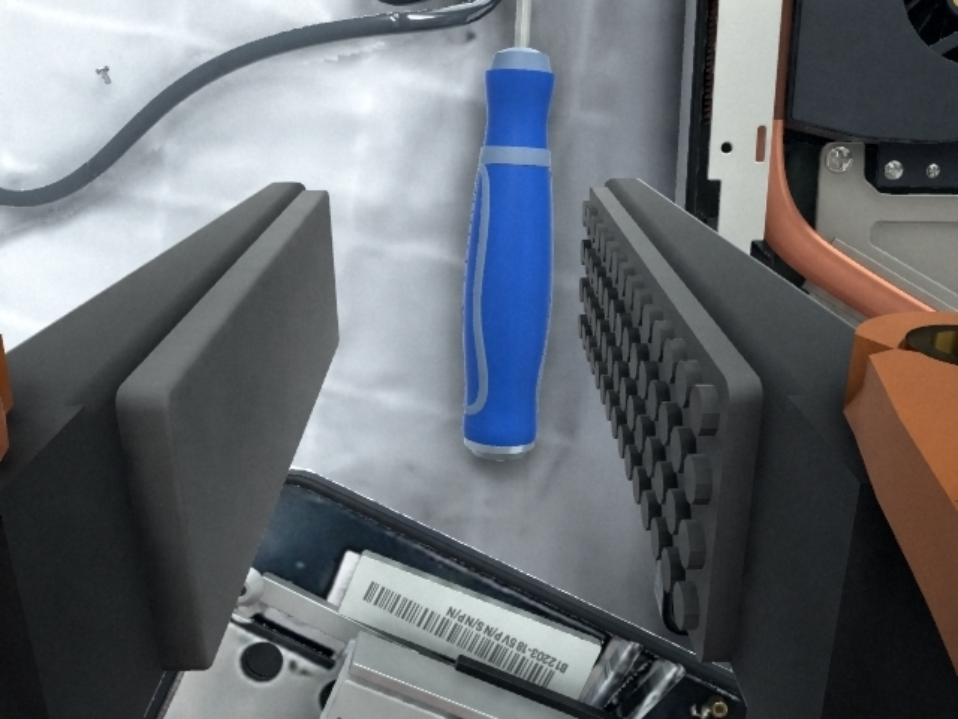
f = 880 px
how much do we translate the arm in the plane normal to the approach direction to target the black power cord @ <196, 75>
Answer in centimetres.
left 6.1 centimetres; up 1.7 centimetres

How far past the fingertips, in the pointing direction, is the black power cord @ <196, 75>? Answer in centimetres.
10.5 centimetres

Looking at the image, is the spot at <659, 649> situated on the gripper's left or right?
right

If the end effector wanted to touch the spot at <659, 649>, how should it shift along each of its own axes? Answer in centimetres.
right 3.9 centimetres; down 8.6 centimetres; forward 3.2 centimetres

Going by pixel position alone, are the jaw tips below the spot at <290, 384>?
no

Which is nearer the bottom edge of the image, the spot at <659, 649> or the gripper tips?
the spot at <659, 649>

